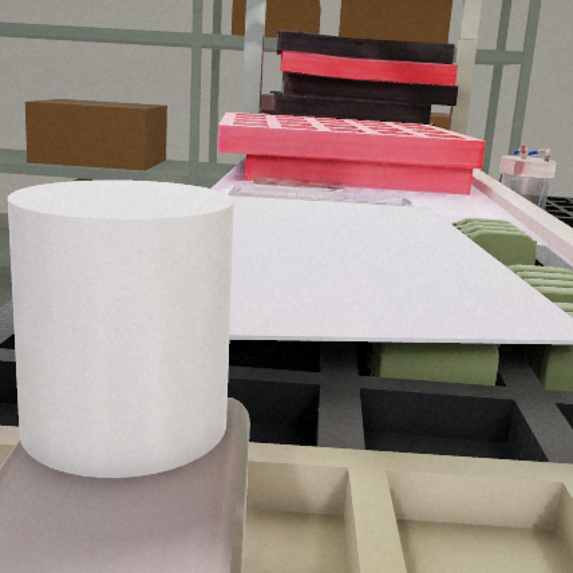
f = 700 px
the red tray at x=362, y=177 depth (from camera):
104.8 cm
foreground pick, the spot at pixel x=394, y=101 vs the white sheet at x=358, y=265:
the white sheet at x=358, y=265
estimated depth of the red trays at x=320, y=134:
102.1 cm
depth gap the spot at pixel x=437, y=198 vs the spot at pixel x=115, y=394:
87.0 cm
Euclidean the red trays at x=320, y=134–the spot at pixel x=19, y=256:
92.3 cm
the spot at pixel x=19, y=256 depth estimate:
12.9 cm
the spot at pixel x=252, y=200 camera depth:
54.8 cm
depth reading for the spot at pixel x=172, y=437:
13.6 cm
